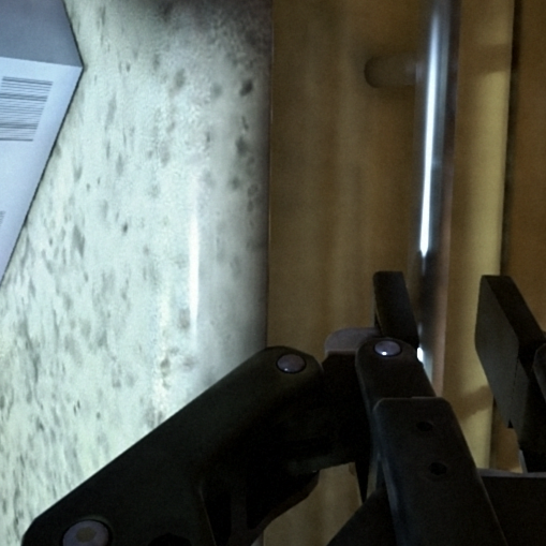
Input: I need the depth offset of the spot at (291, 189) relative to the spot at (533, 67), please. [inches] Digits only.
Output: -2.3
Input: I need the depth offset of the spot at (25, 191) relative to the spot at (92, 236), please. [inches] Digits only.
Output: 1.3
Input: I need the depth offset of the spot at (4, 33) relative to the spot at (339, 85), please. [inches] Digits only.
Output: -1.1
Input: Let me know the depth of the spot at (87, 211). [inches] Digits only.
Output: 6.9
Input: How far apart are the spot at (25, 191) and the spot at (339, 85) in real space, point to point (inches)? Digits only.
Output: 4.1
